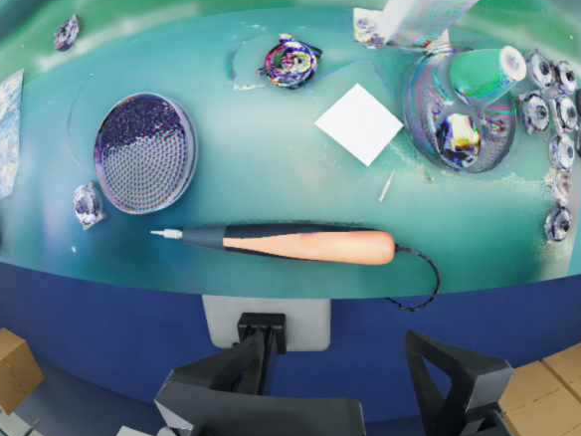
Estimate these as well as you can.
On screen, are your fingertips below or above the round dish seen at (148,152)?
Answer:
below
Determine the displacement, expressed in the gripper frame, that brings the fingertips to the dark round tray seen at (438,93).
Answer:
right by 109 mm, up by 179 mm and forward by 119 mm
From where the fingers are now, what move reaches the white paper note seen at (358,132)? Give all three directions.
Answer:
right by 28 mm, up by 134 mm and forward by 130 mm
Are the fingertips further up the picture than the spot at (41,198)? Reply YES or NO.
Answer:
NO
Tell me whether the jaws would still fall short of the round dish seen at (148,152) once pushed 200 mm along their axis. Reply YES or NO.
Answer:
NO
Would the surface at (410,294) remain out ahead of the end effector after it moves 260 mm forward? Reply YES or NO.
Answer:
NO
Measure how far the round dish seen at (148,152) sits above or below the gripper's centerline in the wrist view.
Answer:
up by 123 mm
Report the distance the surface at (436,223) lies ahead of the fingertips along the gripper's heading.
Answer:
~134 mm
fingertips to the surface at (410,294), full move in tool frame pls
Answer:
right by 96 mm, down by 41 mm and forward by 132 mm
